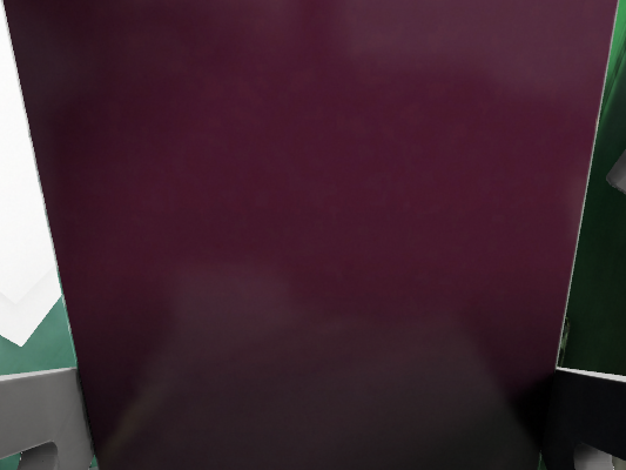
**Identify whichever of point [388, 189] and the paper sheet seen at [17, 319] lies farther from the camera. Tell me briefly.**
the paper sheet seen at [17, 319]

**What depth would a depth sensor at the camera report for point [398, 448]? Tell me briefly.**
Close to 96mm.

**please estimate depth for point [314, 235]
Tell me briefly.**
82mm.

